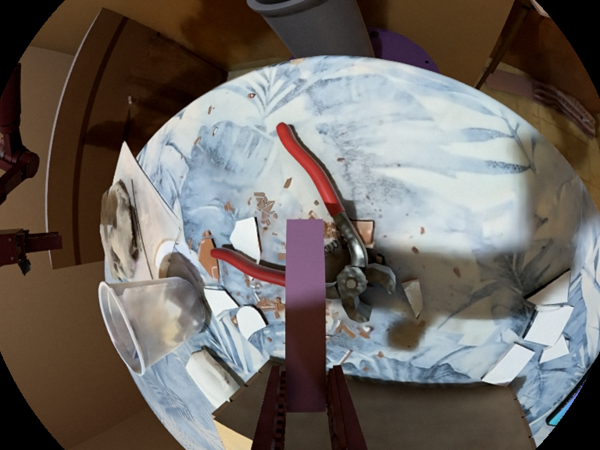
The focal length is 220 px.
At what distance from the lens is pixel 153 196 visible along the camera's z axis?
0.293m

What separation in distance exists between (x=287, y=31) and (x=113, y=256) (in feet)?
1.789

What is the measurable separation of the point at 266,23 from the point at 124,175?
2.547 ft

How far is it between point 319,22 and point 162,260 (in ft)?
1.395

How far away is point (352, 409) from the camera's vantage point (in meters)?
0.062

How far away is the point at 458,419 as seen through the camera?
0.340 ft

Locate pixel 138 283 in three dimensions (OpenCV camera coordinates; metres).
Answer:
(-0.185, 0.068, 0.205)

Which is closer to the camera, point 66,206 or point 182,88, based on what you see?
point 66,206

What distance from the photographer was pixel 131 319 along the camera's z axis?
0.160 m

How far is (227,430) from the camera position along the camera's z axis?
0.402ft

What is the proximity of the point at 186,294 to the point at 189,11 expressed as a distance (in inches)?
39.78

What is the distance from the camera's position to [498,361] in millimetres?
123

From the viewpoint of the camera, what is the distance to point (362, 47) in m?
0.313

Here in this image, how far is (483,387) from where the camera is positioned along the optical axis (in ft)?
0.417

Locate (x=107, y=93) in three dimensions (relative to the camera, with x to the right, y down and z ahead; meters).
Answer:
(-0.788, -0.538, 0.561)

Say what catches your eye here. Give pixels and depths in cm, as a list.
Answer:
- purple rectangular block [299,342]: 9.7 cm
- red handled tile nippers [344,289]: 16.6 cm
- white shard [217,298]: 24.4 cm
- clear plastic container [153,308]: 19.1 cm

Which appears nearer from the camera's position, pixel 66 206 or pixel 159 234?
pixel 159 234
